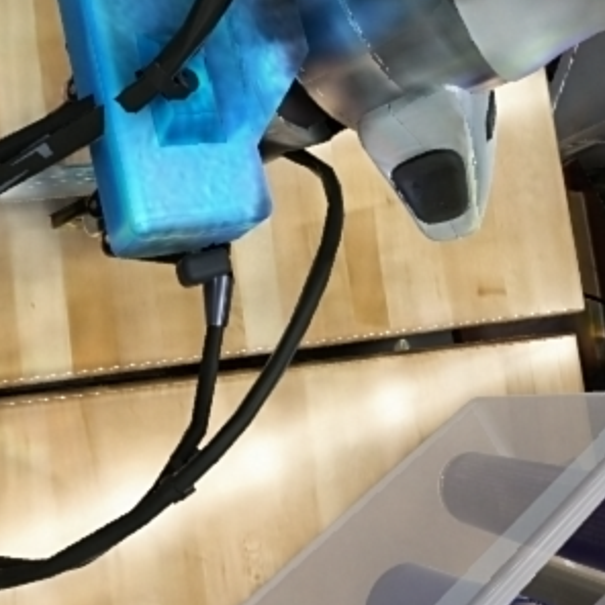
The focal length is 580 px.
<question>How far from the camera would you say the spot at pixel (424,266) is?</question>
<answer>16.5 inches</answer>
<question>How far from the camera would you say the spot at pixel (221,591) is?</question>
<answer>13.0 inches</answer>
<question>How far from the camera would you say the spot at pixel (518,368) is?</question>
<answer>17.5 inches</answer>
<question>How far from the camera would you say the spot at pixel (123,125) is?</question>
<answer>4.9 inches</answer>
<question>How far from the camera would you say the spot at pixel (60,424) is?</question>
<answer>12.0 inches</answer>
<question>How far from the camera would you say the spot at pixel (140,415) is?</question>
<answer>12.7 inches</answer>
